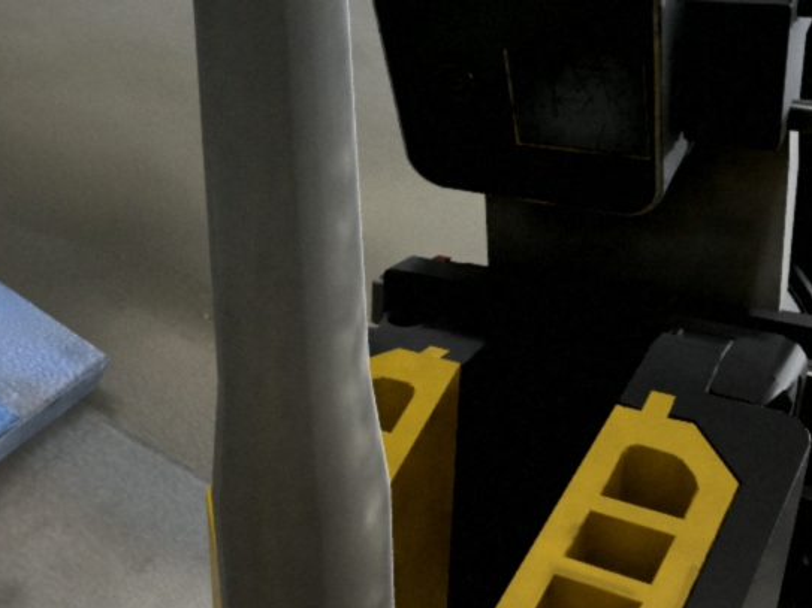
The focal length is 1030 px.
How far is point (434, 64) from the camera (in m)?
0.147
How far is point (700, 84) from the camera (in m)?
0.136
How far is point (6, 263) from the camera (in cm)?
60.5
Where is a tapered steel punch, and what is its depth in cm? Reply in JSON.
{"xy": [274, 54], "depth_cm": 8.1}
